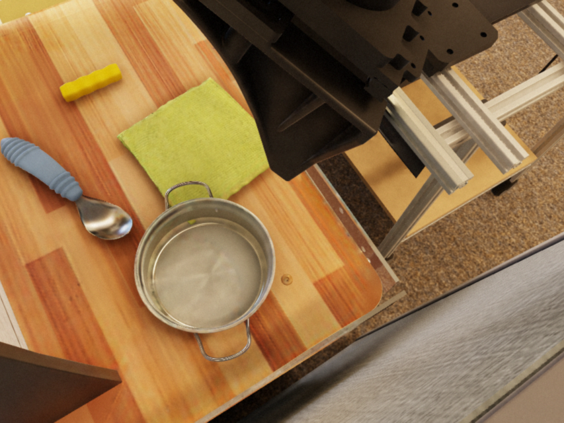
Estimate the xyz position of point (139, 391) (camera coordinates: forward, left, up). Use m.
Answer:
(0.346, 0.097, -0.122)

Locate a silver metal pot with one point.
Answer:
(176,258)

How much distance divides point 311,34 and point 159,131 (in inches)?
8.25

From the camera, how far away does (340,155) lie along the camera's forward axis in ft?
3.42

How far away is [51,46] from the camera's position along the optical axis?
0.46 m

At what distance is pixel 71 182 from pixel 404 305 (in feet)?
2.25

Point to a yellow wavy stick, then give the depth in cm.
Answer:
(106, 73), 43.7 cm

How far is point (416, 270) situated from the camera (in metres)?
0.95

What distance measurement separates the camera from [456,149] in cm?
56.3

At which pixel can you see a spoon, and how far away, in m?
(101, 211), 0.395 m

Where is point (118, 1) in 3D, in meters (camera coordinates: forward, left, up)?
(0.484, 0.156, 0.199)

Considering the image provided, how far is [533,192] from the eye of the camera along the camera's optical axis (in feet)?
3.42

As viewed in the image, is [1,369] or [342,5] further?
[1,369]

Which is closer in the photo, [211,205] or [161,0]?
[211,205]

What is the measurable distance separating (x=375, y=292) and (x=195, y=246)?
5.54 inches

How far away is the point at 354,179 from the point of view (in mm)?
1023

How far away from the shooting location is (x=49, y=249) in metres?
0.38

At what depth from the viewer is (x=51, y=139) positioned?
419 millimetres

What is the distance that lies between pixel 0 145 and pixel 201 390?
25.6 centimetres

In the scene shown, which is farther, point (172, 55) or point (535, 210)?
point (535, 210)
